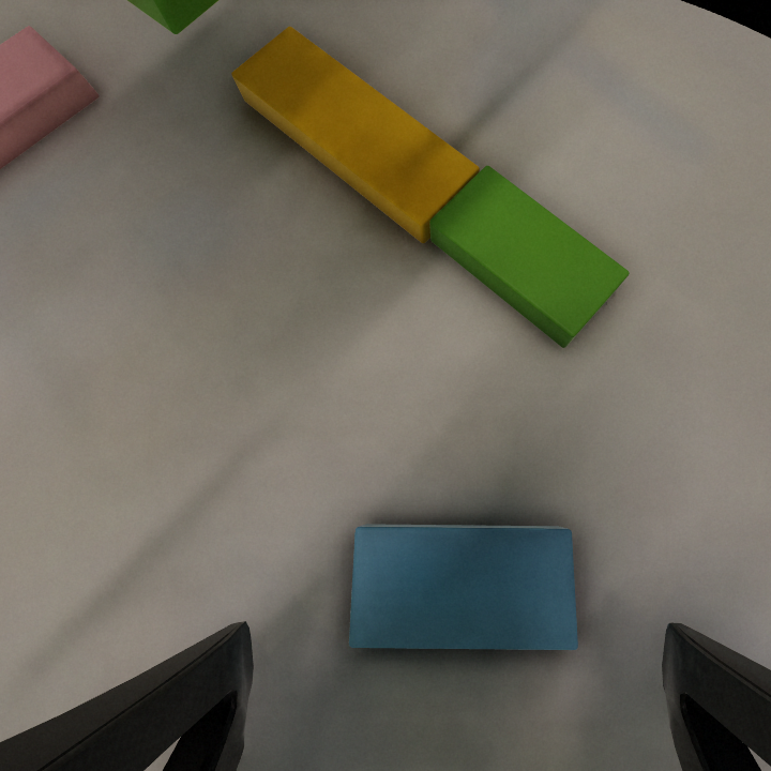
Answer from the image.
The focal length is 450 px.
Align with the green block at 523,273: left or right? Right for the green block at 523,273.
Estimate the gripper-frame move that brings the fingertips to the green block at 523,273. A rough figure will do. The TCP reaches the green block at 523,273 after a tool-frame translation of 0.02 meters to the right, 0.08 meters up and 0.07 meters forward.
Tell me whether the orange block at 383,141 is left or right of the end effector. Left, I think.
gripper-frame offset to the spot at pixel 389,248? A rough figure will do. Using the gripper's own axes, the move from the fingertips to the spot at pixel 389,248 is 0.02 meters to the left, 0.09 meters up and 0.09 meters forward.
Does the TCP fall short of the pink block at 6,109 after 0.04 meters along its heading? yes
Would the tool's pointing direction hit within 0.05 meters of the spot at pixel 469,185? no
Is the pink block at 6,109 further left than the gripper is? yes
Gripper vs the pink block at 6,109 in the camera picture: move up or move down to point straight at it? Go up to aim at the pink block at 6,109.
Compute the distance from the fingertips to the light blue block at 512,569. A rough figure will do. 0.04 meters from the fingertips.
